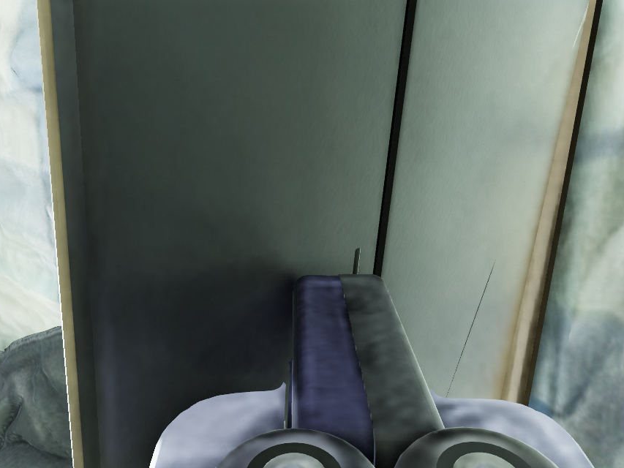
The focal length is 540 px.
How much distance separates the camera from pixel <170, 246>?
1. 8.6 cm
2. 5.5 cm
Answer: 2
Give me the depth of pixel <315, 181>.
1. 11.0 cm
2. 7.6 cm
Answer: 2
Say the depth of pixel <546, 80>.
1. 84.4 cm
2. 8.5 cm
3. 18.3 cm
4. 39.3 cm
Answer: 3
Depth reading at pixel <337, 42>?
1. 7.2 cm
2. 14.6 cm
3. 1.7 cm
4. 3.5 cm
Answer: 1
